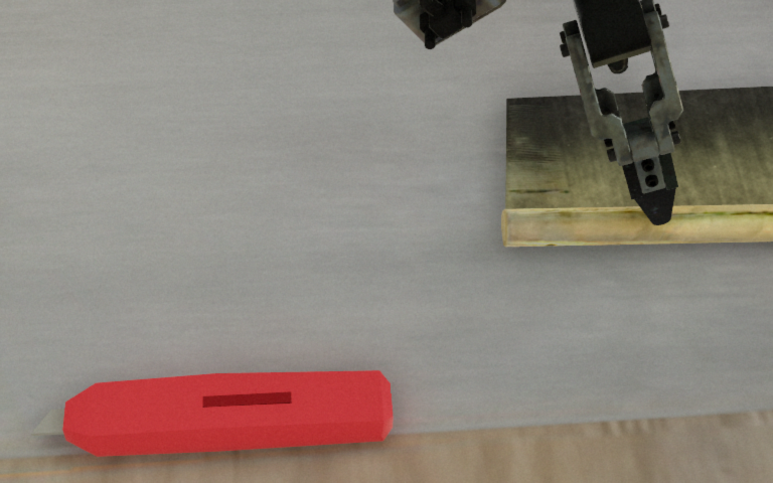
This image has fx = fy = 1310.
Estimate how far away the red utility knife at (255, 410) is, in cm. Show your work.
Actual size ≈ 13.9 cm
Opposite edges: (42, 420), (392, 404)
Size in the image = √((392 − 42)² + (420 − 404)²) = 350 px
Distance from the camera = focal length × actual size ÷ size in the image = 1310 × 13.9 ÷ 350 = 52.0 cm
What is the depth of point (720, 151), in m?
0.627
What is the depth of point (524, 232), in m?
0.589
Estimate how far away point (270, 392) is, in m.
0.523
